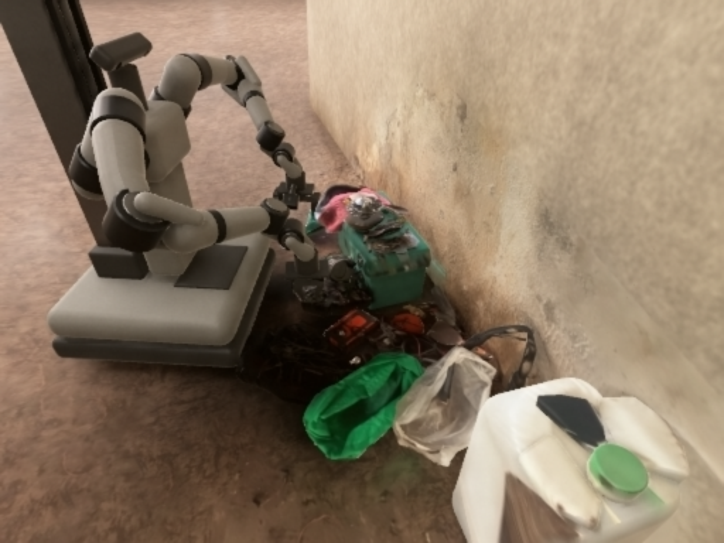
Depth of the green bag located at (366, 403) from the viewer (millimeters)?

The depth is 1001 millimeters.

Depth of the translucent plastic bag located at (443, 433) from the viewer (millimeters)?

The depth is 911 millimeters.

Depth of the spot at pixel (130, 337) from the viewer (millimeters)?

The depth is 1048 millimeters.

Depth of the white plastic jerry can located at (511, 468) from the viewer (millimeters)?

The depth is 625 millimeters.

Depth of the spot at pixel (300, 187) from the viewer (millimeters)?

The depth is 1209 millimeters.

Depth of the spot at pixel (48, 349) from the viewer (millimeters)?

The depth is 1201 millimeters.

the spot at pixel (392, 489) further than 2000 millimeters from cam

No.

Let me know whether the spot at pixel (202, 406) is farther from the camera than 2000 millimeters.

No.

